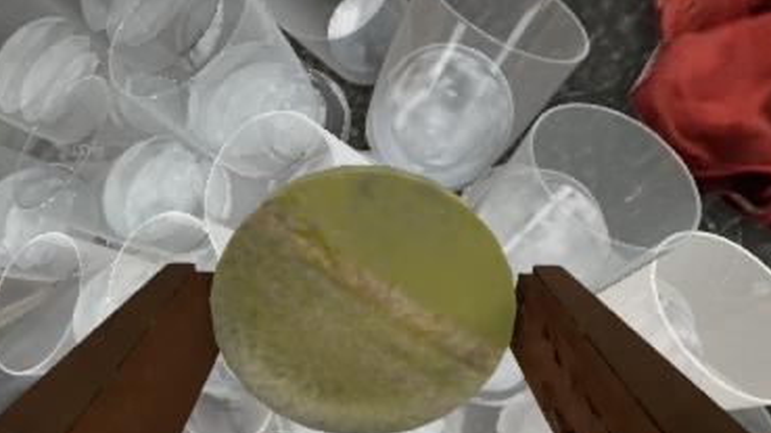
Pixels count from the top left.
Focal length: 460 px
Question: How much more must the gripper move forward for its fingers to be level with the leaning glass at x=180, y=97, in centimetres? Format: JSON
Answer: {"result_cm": 14.8}

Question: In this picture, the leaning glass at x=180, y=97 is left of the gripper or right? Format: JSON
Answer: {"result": "left"}

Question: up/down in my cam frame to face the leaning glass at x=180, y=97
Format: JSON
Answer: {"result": "up"}

